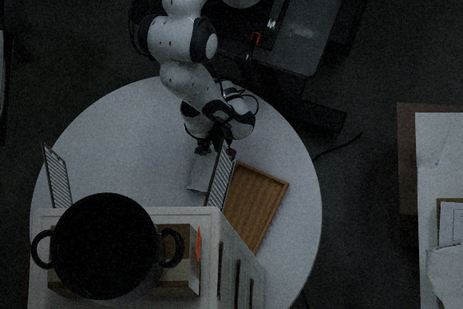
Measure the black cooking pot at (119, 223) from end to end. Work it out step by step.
Real size ≈ 26.4 cm
Opposite edges: (62, 215), (156, 284)
Apparent size = √((156 - 62)² + (284 - 215)²) = 117 px
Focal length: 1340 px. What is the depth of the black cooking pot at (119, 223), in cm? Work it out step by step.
Depth = focal length · real size / apparent size = 1340 · 26.4 / 117 = 302.4 cm
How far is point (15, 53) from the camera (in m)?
5.127
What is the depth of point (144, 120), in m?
4.195
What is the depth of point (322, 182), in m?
4.835
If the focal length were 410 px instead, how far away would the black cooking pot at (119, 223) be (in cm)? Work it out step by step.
Depth = focal length · real size / apparent size = 410 · 26.4 / 117 = 92.5 cm
